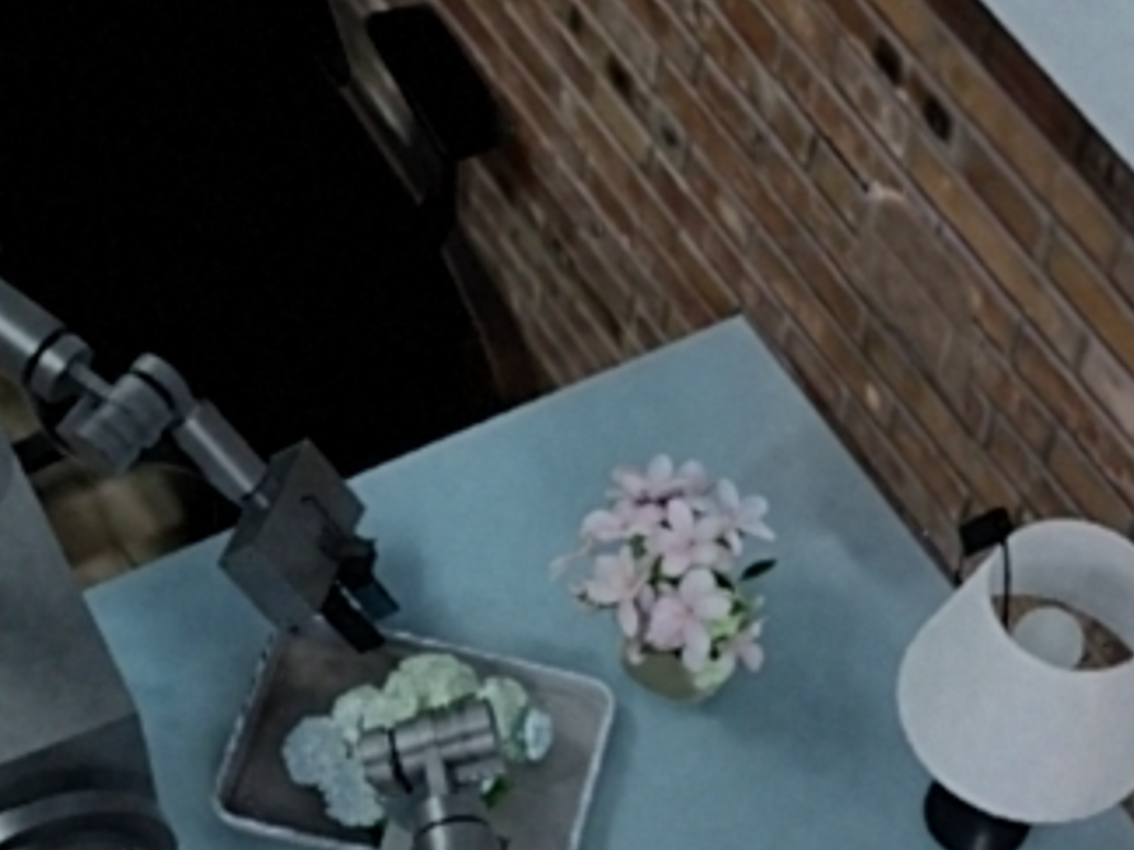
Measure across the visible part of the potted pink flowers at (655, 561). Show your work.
True size ~ 18.2 cm
Edge pixels: (588, 517), (759, 631)
Size in pixels = sqrt((759 - 588)**2 + (631 - 517)**2) = 206 px
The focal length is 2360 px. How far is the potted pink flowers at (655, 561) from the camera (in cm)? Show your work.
Distance from the camera = focal length * true size / size in pixels = 2360 * 18.2 / 206 = 208.5 cm
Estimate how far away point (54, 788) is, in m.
1.373
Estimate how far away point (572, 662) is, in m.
2.145
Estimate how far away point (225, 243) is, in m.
2.703
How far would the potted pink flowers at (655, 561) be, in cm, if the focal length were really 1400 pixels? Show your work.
Distance from the camera = focal length * true size / size in pixels = 1400 * 18.2 / 206 = 123.7 cm
